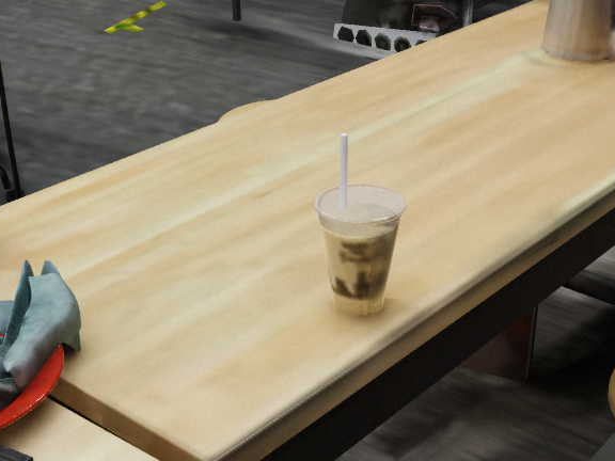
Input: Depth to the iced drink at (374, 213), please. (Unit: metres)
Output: 1.17m.
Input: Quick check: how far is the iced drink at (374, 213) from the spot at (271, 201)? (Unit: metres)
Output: 0.35m.
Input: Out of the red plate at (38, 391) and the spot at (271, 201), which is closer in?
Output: The red plate at (38, 391).
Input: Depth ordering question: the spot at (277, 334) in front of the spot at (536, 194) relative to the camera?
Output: Yes.
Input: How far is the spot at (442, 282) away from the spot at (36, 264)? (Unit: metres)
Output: 0.49m.
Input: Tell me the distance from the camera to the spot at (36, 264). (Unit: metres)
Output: 1.33m.
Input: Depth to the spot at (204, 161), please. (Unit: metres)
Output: 1.61m.
